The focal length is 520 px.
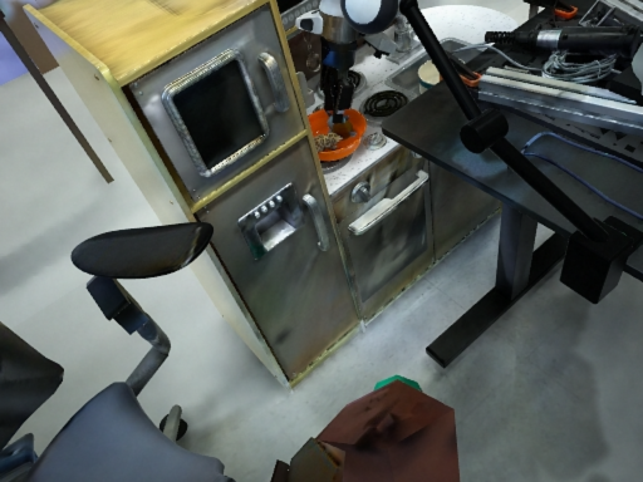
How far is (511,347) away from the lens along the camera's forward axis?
1.418 metres

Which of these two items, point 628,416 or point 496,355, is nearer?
point 628,416

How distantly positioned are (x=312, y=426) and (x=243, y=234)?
0.638m

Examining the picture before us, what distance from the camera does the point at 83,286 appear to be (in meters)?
1.892

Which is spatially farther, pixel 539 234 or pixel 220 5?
pixel 539 234

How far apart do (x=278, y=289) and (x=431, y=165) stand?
499mm

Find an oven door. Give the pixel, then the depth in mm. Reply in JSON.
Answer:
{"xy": [379, 245], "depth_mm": 1359}

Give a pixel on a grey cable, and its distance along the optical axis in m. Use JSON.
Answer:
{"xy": [612, 59], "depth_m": 0.843}

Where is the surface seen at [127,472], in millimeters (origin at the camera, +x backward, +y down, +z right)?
(-876, 387, -324)

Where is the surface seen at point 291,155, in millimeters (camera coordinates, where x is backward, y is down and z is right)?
(-996, -163, -56)

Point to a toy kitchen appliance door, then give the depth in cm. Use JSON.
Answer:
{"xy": [196, 99], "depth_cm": 80.3}

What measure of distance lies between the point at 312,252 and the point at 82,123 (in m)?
1.956

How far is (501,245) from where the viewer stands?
52.40 inches

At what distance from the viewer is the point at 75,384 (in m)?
1.626

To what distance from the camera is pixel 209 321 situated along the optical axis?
1677 mm

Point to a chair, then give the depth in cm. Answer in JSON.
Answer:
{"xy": [104, 449], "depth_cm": 91.1}

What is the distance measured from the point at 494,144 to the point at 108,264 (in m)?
0.563

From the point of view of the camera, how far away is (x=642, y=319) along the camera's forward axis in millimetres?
1393

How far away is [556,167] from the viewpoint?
775 mm

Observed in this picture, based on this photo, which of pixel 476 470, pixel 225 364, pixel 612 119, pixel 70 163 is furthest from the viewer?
pixel 70 163

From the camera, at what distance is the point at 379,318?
1559 millimetres
